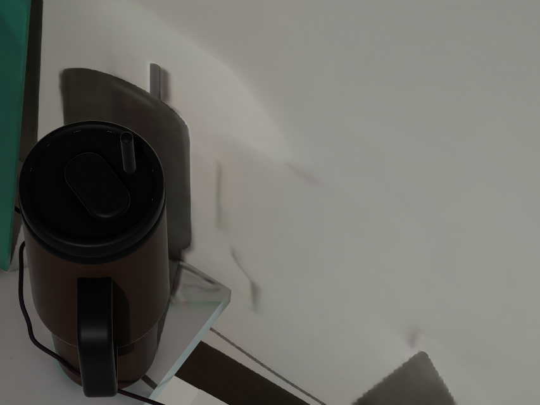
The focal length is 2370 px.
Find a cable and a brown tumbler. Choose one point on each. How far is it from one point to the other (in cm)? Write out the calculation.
Cable: at (28, 318), depth ≈ 178.6 cm
Brown tumbler: at (103, 297), depth ≈ 161.4 cm
Offset in the image plane ≈ 7.6 cm
Depth offset = 178.6 - 161.4 = 17.2 cm
Distance = √(offset in the image plane² + depth offset²) = √(7.6² + 17.2²) = 18.8 cm
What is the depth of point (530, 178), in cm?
146.7
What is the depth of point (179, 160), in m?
1.74
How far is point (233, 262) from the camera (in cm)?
182.7
